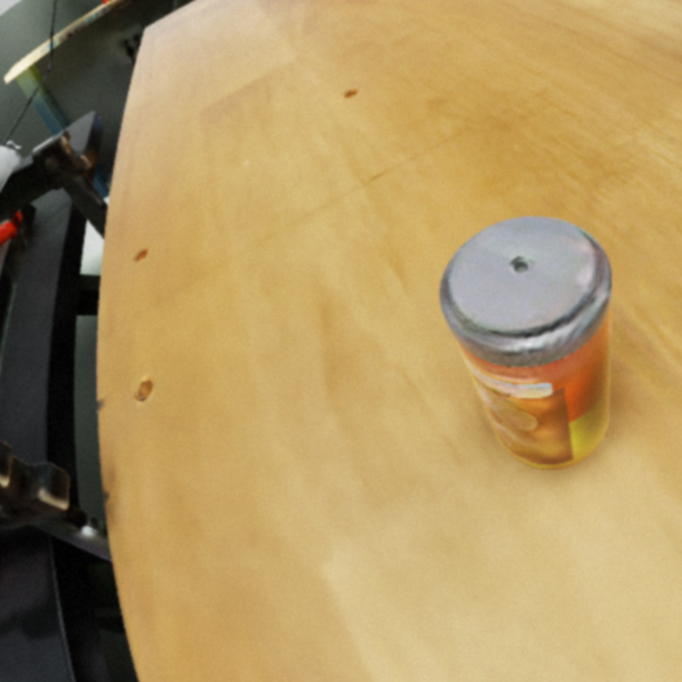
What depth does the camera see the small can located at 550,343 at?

7 centimeters.

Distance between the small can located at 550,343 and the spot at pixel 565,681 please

7 centimeters.

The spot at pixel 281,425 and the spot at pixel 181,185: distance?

16 centimeters.

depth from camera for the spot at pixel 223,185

24 centimeters.

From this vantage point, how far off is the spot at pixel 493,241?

8 centimeters.

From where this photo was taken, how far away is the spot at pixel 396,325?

15 centimeters.

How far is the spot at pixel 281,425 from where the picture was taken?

15 centimeters.

